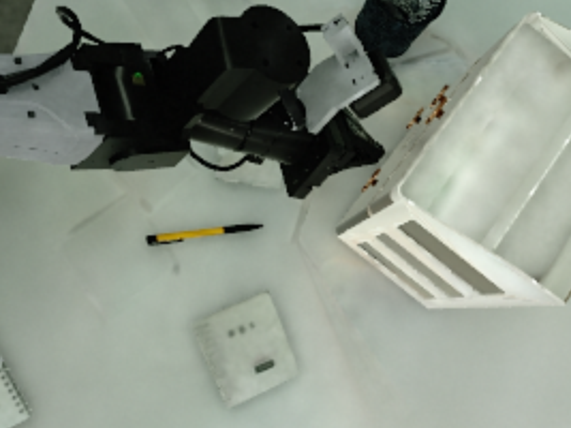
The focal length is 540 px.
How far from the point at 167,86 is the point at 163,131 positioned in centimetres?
4.0

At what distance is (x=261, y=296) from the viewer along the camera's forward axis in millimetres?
620

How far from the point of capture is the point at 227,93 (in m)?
0.36

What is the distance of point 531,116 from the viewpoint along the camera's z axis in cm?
49.2

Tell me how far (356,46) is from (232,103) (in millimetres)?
115

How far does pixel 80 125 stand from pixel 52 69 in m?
0.04

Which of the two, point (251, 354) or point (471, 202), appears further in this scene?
point (251, 354)

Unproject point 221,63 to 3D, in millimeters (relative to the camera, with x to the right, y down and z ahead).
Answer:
(-40, -92, 332)

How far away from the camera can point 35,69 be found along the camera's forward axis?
0.31 metres

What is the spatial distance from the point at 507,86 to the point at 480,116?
0.04m

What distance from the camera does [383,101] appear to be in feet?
1.39

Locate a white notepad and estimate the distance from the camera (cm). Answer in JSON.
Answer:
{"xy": [261, 362], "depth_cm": 60.6}

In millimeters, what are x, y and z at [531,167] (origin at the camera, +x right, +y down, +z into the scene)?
(218, -40, 483)

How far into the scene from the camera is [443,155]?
47.3 centimetres

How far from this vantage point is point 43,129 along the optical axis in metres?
0.32

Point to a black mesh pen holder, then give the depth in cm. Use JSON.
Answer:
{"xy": [375, 31], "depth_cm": 66.1}

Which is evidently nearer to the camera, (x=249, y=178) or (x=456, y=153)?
(x=456, y=153)

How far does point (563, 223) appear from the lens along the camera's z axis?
477 millimetres

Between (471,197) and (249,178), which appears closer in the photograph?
(471,197)
